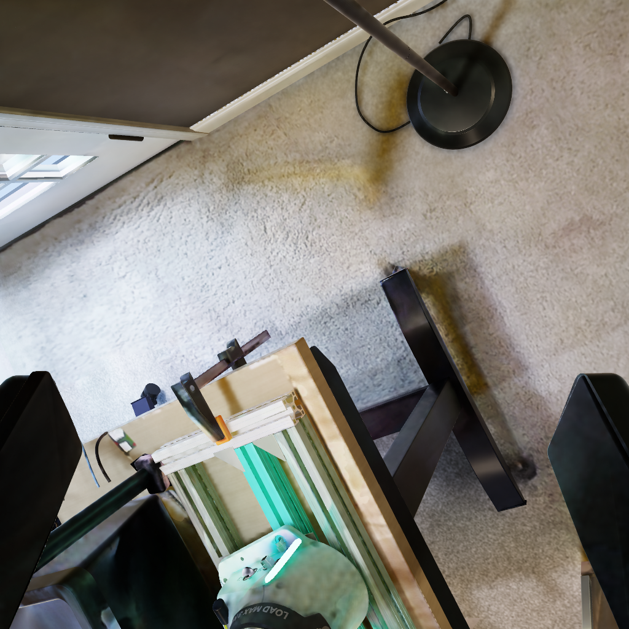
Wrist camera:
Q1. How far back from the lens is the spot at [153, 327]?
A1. 1720 millimeters

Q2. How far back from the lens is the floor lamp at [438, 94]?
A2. 1198 millimeters

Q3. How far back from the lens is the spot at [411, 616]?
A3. 742 millimeters

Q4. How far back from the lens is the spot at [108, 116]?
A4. 1155 millimeters

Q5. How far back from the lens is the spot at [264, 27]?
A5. 1036 millimeters

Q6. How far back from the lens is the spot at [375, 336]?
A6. 1431 millimeters

